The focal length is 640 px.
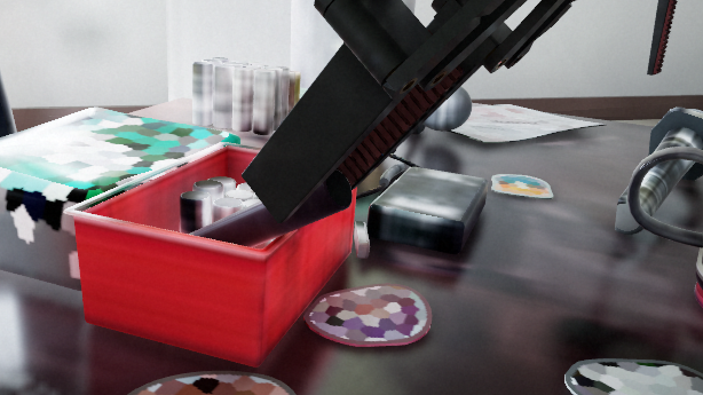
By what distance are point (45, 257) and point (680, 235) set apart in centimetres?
33.4

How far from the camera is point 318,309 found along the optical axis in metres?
0.315

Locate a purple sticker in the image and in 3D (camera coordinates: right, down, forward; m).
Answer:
(408, 311), at (0.028, 0.057, 0.320)

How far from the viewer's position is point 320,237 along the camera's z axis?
1.044 ft

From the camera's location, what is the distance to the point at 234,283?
25.5 cm

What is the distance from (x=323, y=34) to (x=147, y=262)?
55.1 centimetres

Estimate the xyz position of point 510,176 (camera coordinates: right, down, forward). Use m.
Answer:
(0.138, -0.018, 0.563)

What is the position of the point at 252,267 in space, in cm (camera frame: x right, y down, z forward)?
(-3.8, 2.7, 24.9)

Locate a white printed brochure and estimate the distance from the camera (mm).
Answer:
(515, 129), 739 mm

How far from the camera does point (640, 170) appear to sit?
1.182ft

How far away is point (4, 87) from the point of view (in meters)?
0.849

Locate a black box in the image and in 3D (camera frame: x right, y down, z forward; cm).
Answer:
(435,223), at (5.1, 1.6, 39.2)

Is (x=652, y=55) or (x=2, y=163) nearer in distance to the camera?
(x=2, y=163)

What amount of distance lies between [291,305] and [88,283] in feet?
0.290

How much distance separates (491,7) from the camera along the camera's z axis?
157 millimetres

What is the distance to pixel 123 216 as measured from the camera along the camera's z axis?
302mm

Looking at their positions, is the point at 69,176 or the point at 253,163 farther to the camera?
the point at 69,176

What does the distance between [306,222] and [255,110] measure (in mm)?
259

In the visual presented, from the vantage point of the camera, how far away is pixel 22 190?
30.1cm

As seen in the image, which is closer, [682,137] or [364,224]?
[364,224]

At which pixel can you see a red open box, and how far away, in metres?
(206,276), 0.258 metres
